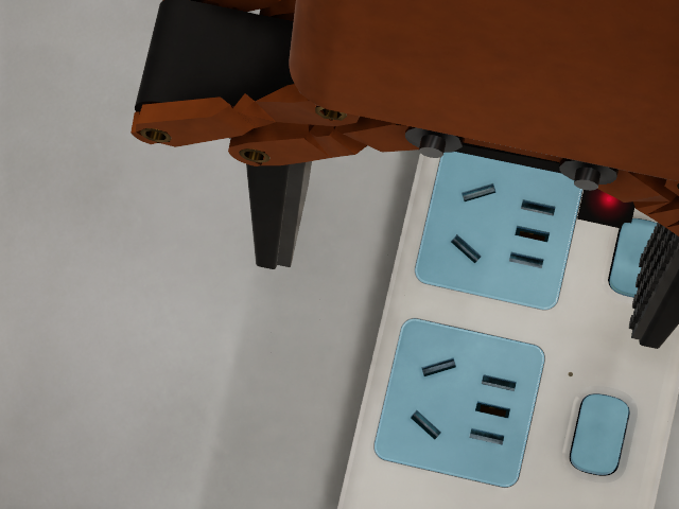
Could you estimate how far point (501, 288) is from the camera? approx. 60.8cm
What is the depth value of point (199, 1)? approx. 50.6cm
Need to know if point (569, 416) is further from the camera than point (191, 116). yes
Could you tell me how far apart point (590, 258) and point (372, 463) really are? approx. 6.9cm
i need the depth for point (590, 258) approx. 60.8cm
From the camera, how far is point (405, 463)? approx. 60.2cm
